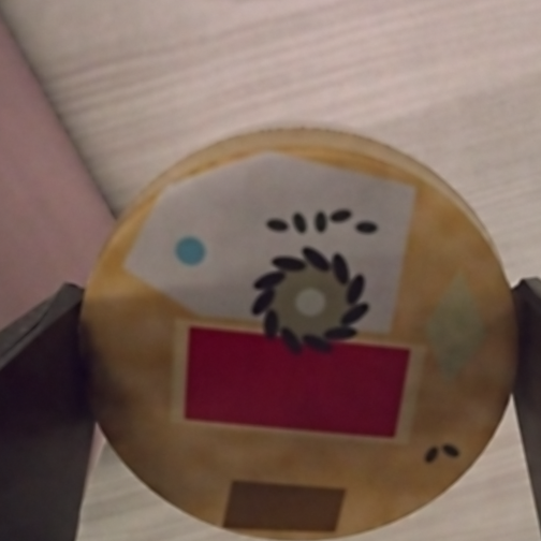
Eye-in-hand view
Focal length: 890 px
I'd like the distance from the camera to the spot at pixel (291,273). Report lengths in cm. 13.2 centimeters.
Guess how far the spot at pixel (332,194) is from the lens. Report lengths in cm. 12.8 centimeters.
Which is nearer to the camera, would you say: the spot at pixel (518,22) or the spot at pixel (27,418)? The spot at pixel (27,418).
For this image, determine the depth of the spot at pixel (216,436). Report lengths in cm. 14.3 centimeters.
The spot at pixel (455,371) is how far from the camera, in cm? 13.8 centimeters.
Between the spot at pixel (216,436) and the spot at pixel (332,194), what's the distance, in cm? 4.4 centimeters.
